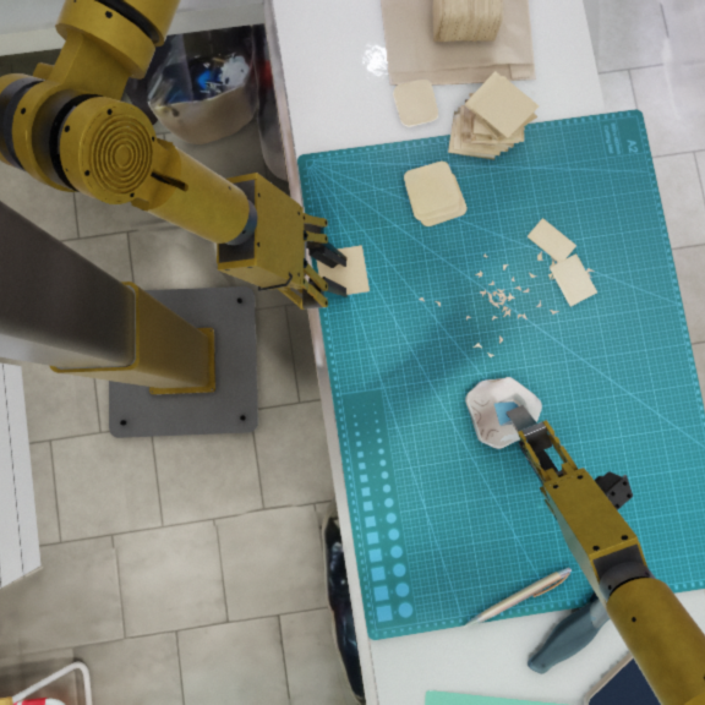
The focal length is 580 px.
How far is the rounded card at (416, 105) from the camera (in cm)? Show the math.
Real size ≈ 5.8 cm
Edge pixels: (410, 82), (421, 124)
Size in pixels = sqrt((421 - 410)^2 + (124 - 82)^2) = 43 px
Depth = focal length * real size / size in pixels = 580 * 5.8 / 43 = 78.2 cm
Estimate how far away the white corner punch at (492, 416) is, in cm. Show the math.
Real size ≈ 7.8 cm
Edge pixels: (476, 433), (523, 386)
Size in pixels = sqrt((523 - 476)^2 + (433 - 386)^2) = 66 px
Depth = focal length * real size / size in pixels = 580 * 7.8 / 66 = 68.5 cm
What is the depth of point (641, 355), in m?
0.721
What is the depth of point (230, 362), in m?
1.759
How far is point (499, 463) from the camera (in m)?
0.706
